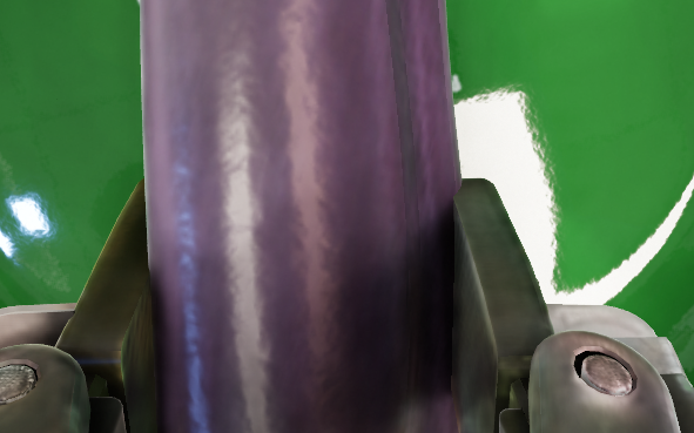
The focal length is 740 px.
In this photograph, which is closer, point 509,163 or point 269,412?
point 269,412

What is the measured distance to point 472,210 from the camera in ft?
0.301

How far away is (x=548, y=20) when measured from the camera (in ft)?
0.429

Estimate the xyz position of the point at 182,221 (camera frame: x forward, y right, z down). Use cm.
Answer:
(7.5, -1.7, 0.0)

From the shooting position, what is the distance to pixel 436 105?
0.091 metres

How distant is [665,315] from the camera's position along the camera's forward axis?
14.3 centimetres

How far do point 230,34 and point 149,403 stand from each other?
39 millimetres

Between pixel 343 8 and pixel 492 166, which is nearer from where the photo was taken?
pixel 343 8

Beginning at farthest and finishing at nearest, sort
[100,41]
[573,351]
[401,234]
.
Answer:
[100,41] → [401,234] → [573,351]

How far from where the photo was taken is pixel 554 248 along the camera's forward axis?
142mm

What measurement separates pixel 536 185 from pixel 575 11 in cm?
3.2

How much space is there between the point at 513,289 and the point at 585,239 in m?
0.070

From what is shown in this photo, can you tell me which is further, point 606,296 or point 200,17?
point 606,296

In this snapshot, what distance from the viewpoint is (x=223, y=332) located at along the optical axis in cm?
7.6

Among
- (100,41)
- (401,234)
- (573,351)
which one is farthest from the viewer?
(100,41)

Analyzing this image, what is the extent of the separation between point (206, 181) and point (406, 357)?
0.033 m

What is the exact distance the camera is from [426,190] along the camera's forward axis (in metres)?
0.091

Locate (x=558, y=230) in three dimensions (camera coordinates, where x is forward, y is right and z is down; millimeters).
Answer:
(141, 40, 3)

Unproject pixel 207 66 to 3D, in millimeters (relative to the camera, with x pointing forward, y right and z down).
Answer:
(71, -13, -14)

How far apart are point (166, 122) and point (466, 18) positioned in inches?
2.90

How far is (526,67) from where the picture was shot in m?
0.133

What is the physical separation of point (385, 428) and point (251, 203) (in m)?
0.031

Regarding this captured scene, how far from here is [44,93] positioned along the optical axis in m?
0.132
